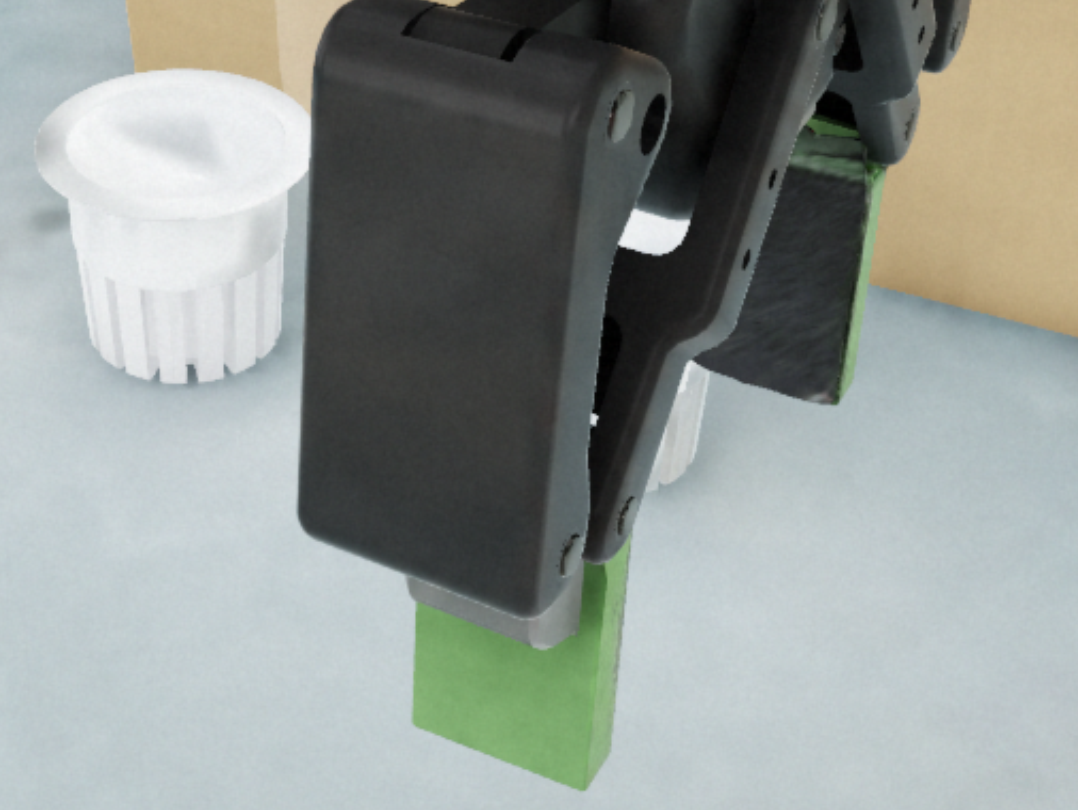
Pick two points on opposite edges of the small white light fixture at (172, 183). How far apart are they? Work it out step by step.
Actual size ≈ 7.8 cm
Opposite edges: (172, 70), (172, 383)
Size in pixels = 383 - 70 = 313 px
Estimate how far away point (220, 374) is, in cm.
50.6
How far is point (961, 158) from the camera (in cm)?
49.6
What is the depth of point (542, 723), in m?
0.25
